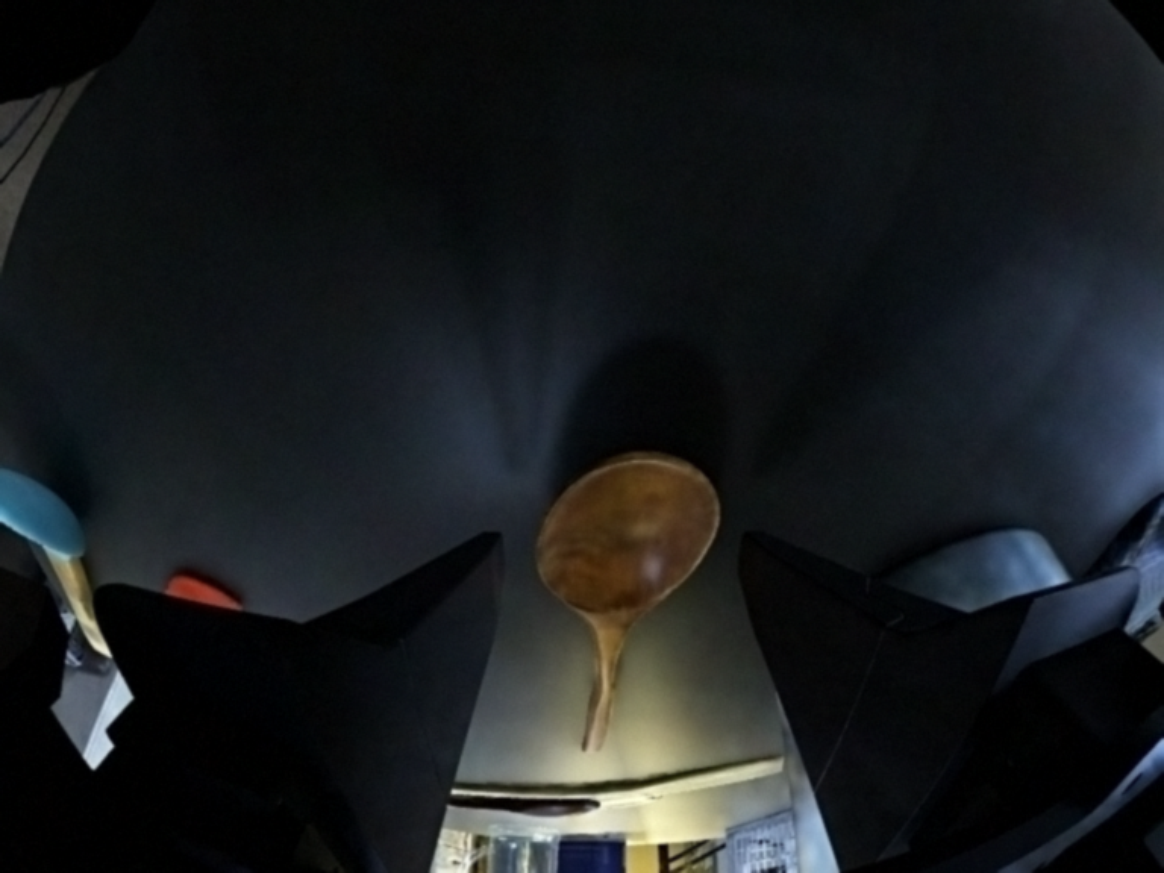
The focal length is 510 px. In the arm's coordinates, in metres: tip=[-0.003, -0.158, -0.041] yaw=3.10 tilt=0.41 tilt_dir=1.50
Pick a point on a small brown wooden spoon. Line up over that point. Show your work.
Small brown wooden spoon: pixel (596, 558)
Where the gripper would land: (622, 524)
Offset right in the image: about -0.005 m
Offset up in the image: about -0.013 m
Image right, in the arm's axes = (cos(yaw), sin(yaw)) = (cos(3.10), sin(3.10)) = (-0.999, 0.042)
Image up, in the arm's axes = (-sin(yaw), cos(yaw)) = (-0.042, -0.999)
Move = offset right * image right + offset up * image up = -0.005 * (-0.999, 0.042) + (-0.013) * (-0.042, -0.999) = (0.006, 0.013) m
New position = tip + move = (-0.003, -0.158) + (0.006, 0.013) = (0.003, -0.145) m
Distance to move = sqrt(0.006^2 + 0.013^2) = 0.014 m
Lined up before the move (within 0.02 m)? 0.014 < 0.02, so yes
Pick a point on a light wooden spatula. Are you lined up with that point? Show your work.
Light wooden spatula: pixel (702, 779)
Where the gripper would land: (622, 524)
Offset right in the image: about 0.077 m
Offset up in the image: about -0.282 m
Image right, in the arm's axes = (cos(yaw), sin(yaw)) = (cos(3.10), sin(3.10)) = (-0.999, 0.042)
Image up, in the arm's axes = (-sin(yaw), cos(yaw)) = (-0.042, -0.999)
Move = offset right * image right + offset up * image up = 0.077 * (-0.999, 0.042) + (-0.282) * (-0.042, -0.999) = (-0.065, 0.285) m
New position = tip + move = (-0.003, -0.158) + (-0.065, 0.285) = (-0.068, 0.127) m
Distance to move = sqrt((-0.065)^2 + 0.285^2) = 0.292 m
Lined up (within 0.02 m)? 0.292 >= 0.02, so no
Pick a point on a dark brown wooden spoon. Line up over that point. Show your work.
Dark brown wooden spoon: pixel (537, 810)
Where the gripper would land: (622, 524)
Offset right in the image: about -0.043 m
Offset up in the image: about -0.347 m
Image right, in the arm's axes = (cos(yaw), sin(yaw)) = (cos(3.10), sin(3.10)) = (-0.999, 0.042)
Image up, in the arm's axes = (-sin(yaw), cos(yaw)) = (-0.042, -0.999)
Move = offset right * image right + offset up * image up = -0.043 * (-0.999, 0.042) + (-0.347) * (-0.042, -0.999) = (0.058, 0.345) m
New position = tip + move = (-0.003, -0.158) + (0.058, 0.345) = (0.055, 0.187) m
Distance to move = sqrt(0.058^2 + 0.345^2) = 0.350 m
Lined up before the move (within 0.02 m)? 0.350 >= 0.02, so no
